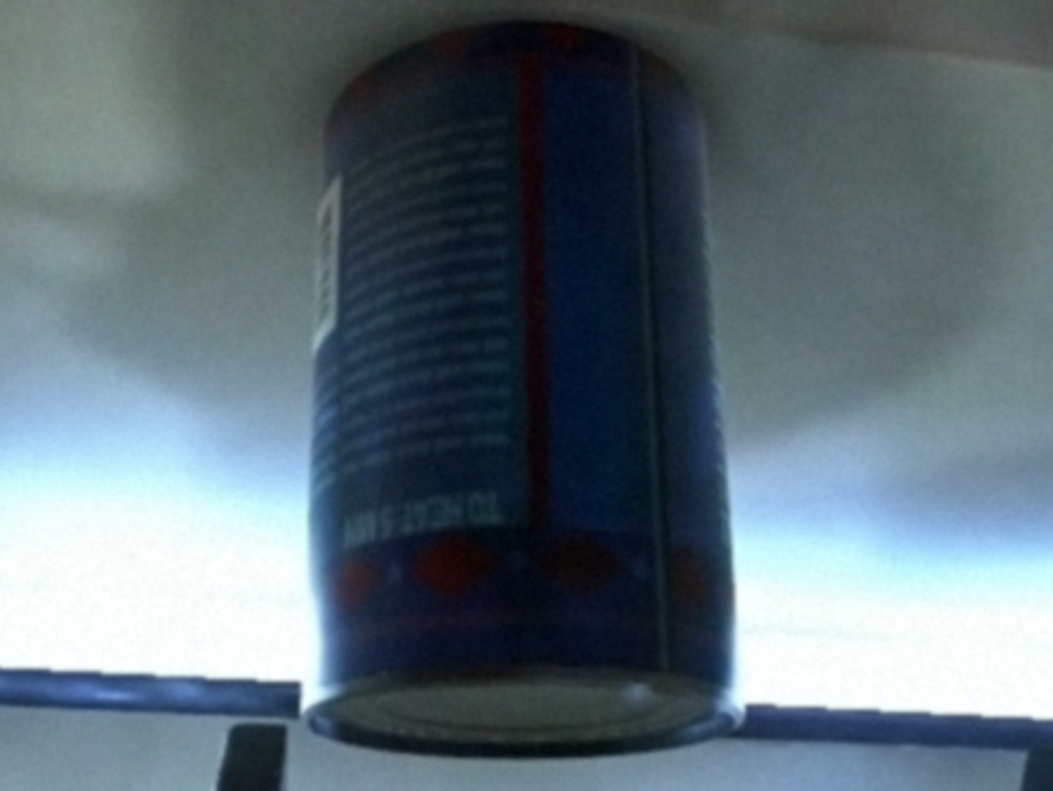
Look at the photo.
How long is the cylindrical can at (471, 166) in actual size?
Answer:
132 mm
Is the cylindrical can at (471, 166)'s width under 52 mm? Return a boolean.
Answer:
false
